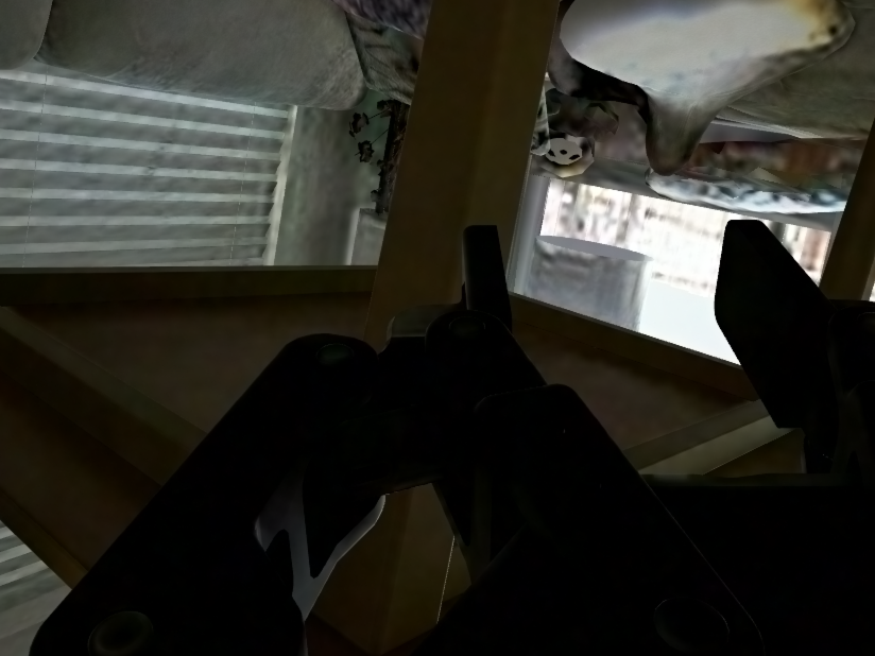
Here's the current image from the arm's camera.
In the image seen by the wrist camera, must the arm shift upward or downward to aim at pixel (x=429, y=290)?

Down, toward pixel (x=429, y=290).

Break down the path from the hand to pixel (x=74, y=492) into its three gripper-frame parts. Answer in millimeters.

174 millimetres left, 156 millimetres down and 110 millimetres forward.

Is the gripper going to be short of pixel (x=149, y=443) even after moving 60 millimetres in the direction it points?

yes

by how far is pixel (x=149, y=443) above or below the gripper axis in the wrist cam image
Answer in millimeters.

Approximately 153 millimetres down.

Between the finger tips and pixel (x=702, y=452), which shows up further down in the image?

In the image, pixel (x=702, y=452) appears further down.

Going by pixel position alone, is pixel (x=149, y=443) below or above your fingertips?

In the camera image, pixel (x=149, y=443) is below the fingertips.

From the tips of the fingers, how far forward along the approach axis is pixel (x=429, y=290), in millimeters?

About 70 millimetres along the axis.

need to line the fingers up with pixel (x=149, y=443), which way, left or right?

Left, as far as I can tell.

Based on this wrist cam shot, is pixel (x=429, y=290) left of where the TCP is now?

yes

